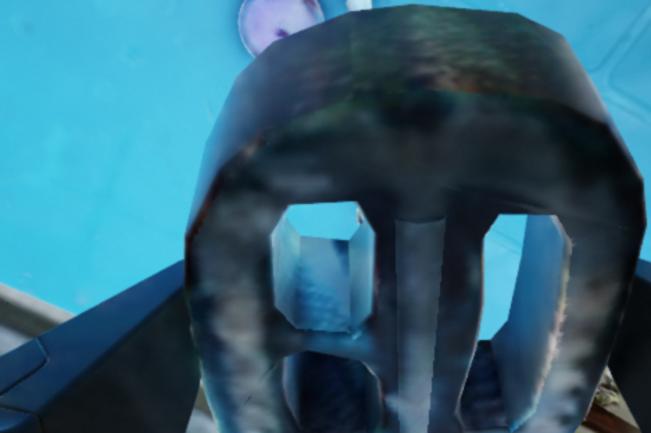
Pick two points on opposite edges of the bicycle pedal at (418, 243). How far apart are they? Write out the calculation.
True size ≈ 5.8 cm
Endpoints: (193, 200), (632, 284)
Apparent size = √((632 − 193)² + (284 − 200)²) = 447 px
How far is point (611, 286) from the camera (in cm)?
8.7
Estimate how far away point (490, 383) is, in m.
0.12
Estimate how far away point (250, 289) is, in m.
0.08
